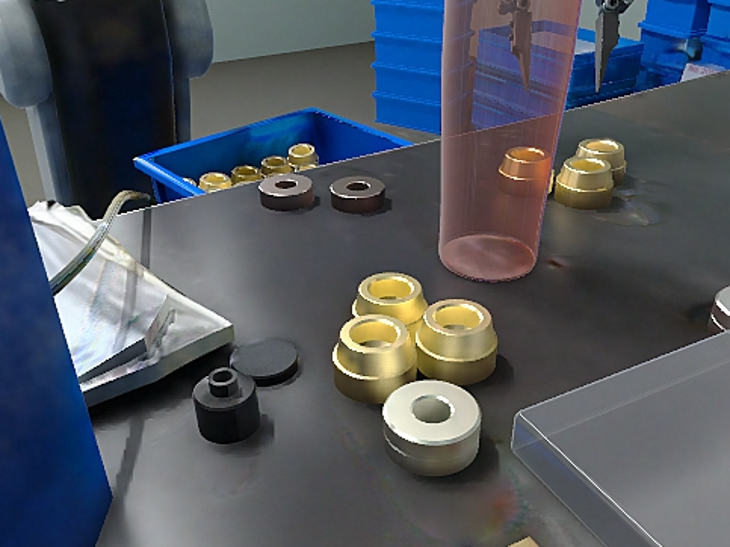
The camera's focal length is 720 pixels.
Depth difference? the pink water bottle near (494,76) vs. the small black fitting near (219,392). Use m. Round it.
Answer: roughly 0.06 m
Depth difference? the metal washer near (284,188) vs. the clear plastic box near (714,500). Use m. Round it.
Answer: roughly 0.29 m
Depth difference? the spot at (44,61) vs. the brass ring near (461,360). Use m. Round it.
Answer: roughly 0.54 m
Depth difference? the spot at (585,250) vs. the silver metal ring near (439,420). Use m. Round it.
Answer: roughly 0.15 m
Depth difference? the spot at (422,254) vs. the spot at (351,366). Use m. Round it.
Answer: roughly 0.13 m
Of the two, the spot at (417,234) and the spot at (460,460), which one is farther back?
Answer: the spot at (417,234)
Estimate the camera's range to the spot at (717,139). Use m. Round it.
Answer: roughly 0.63 m
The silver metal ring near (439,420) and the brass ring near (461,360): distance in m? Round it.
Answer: roughly 0.04 m
